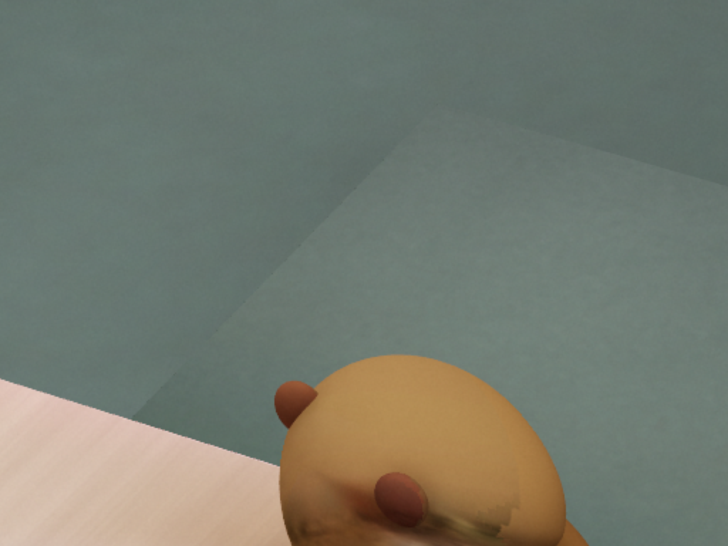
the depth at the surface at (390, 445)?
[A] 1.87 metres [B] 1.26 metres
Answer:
B
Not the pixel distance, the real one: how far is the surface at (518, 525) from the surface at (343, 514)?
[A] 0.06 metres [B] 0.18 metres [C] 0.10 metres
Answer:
A
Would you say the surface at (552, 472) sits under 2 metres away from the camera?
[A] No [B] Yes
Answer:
B
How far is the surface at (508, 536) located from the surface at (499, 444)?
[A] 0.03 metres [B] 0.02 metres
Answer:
A
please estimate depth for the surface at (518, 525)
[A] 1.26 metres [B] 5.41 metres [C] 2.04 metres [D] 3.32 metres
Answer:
A
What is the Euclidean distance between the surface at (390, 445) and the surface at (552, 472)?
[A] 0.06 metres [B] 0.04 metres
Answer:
A
